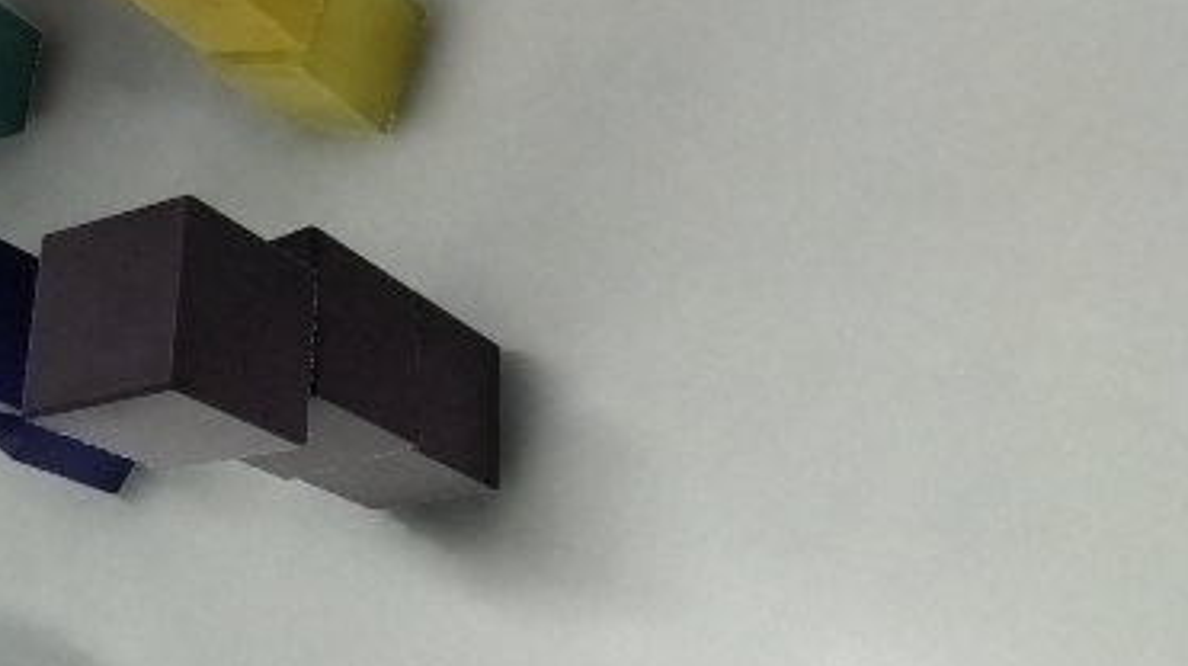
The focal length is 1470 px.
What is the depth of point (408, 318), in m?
0.22
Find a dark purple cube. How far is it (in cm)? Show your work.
Position in the image: (180, 321)
Edges: (32, 324), (313, 341)
Size in the image = √((313 - 32)² + (341 - 324)²) = 282 px
Physical size ≈ 3.5 cm
Distance = focal length × physical size / size in the image = 1470 × 3.5 / 282 = 18.2 cm
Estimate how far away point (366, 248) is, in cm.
26.8
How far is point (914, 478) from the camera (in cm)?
20.8
